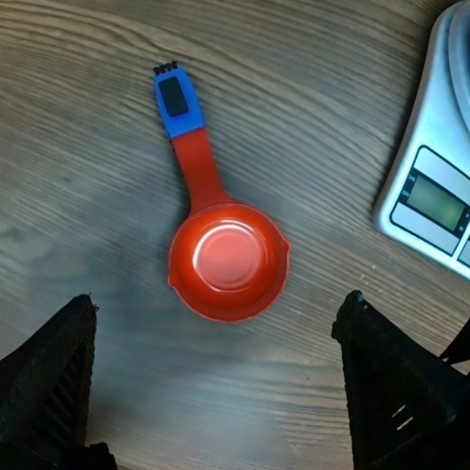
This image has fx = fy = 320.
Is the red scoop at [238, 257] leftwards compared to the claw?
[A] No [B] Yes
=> A
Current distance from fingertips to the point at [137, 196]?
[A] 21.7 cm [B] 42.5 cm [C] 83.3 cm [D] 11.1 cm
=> D
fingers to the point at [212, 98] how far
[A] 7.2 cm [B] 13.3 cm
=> B
